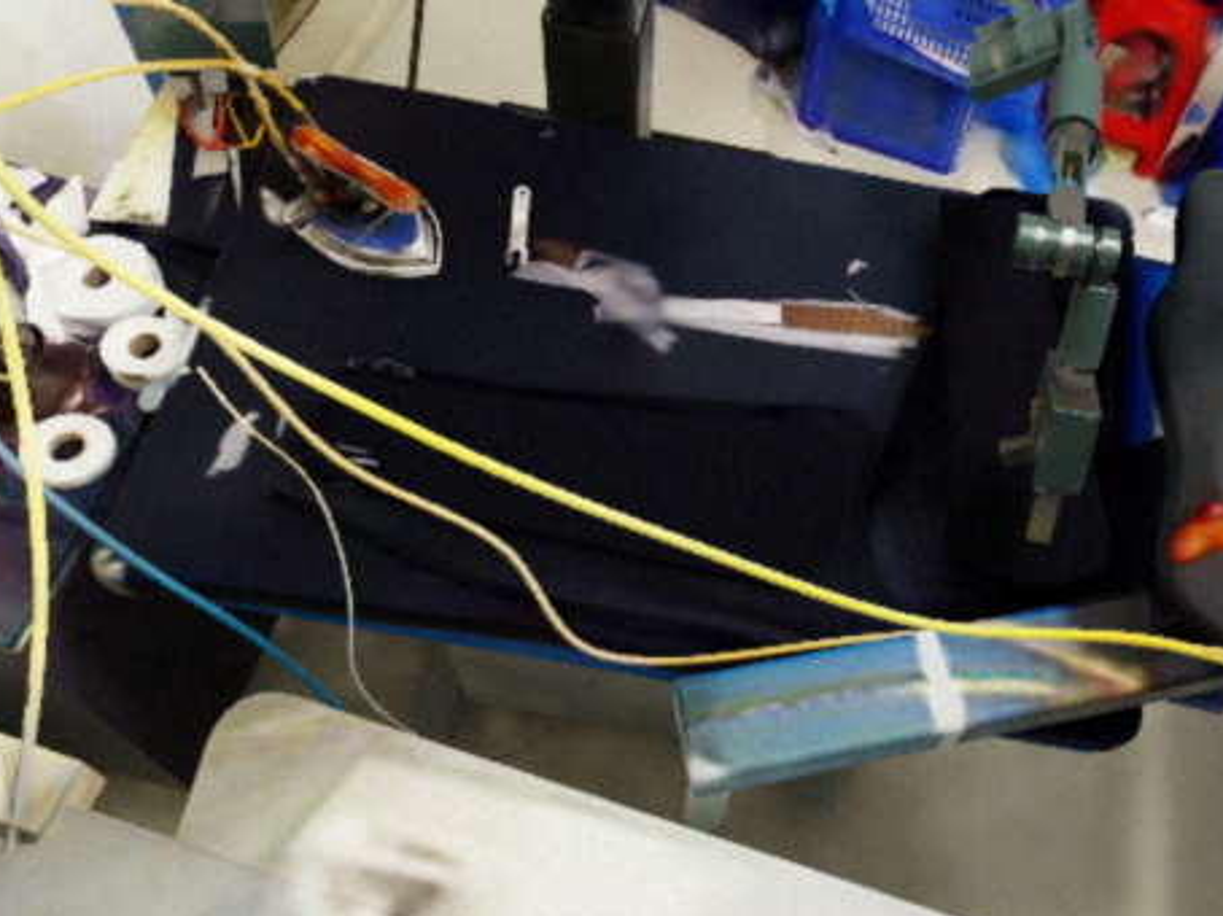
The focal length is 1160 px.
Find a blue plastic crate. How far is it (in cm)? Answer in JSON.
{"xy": [871, 106], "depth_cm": 259.0}
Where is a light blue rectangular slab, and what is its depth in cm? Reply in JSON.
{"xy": [742, 723], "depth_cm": 114.6}
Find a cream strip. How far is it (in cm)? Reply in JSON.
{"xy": [144, 171], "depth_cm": 149.5}
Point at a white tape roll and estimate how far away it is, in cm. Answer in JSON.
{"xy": [130, 338], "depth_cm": 137.1}
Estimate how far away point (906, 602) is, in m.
1.300
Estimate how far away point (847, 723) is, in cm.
115.3
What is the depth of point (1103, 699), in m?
1.186
